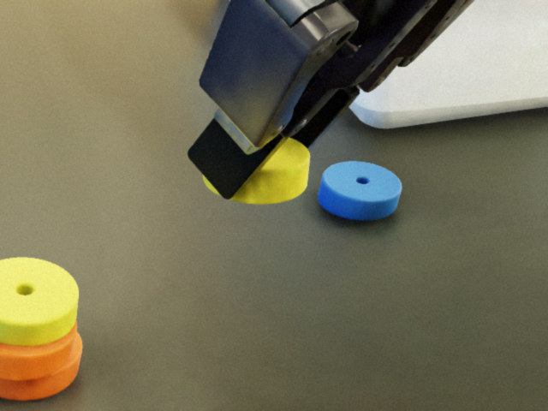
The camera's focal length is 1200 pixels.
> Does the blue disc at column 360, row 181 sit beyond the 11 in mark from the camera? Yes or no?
yes
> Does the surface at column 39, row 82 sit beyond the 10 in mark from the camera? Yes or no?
yes
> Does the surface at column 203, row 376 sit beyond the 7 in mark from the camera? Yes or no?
yes
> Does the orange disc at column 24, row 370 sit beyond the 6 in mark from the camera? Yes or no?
yes
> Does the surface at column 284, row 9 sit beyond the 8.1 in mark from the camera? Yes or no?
yes
